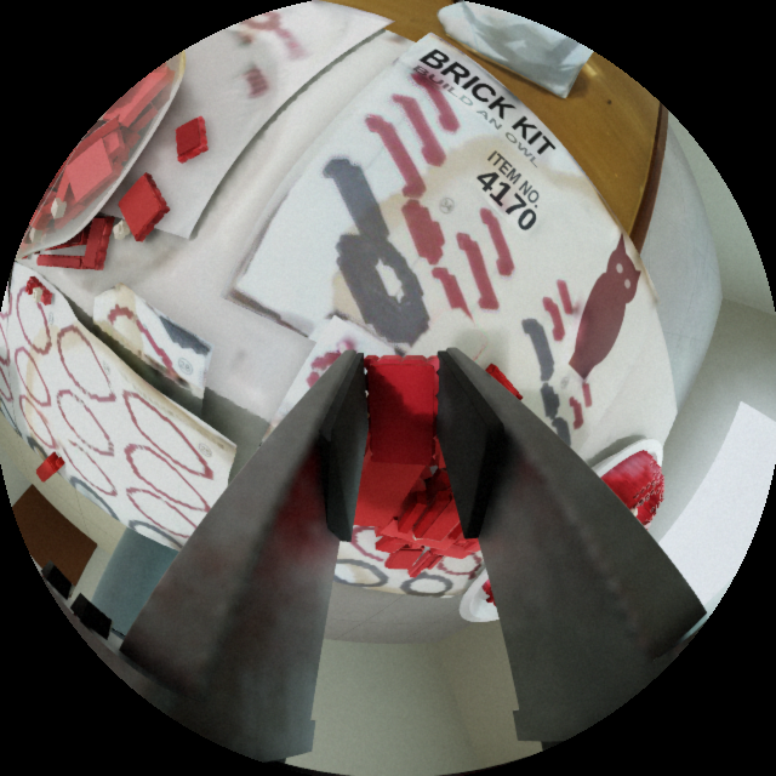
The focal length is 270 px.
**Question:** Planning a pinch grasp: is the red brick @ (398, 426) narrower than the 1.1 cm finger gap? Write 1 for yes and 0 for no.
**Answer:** 0

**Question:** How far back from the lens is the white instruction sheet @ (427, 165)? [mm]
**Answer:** That's 102 mm.

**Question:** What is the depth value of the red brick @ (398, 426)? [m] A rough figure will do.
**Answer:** The camera is 0.09 m from the red brick @ (398, 426).

